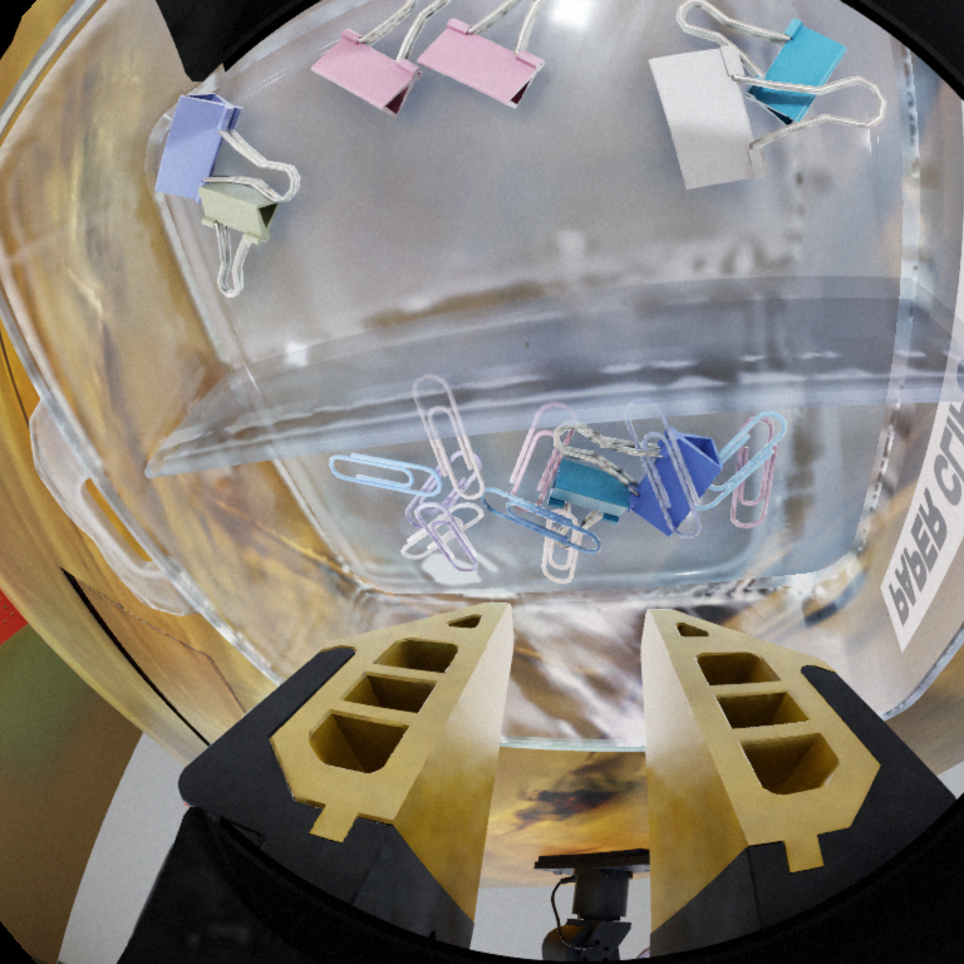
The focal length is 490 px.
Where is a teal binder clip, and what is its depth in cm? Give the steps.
Position in the image: (598, 498)
Edges: (552, 485), (625, 510)
Span in pixels = sqrt((625 - 552)**2 + (510 - 485)**2) = 77 px
Actual span ~ 1.6 cm
Depth = focal length * actual span / span in pixels = 490 * 1.6 / 77 = 10.2 cm
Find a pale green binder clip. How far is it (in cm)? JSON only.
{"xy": [217, 198], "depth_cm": 6.1}
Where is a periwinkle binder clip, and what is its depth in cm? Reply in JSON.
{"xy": [197, 123], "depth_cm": 5.2}
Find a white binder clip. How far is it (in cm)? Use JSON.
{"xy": [717, 129], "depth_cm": 5.0}
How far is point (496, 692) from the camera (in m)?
0.085
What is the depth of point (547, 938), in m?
0.375
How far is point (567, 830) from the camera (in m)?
0.347
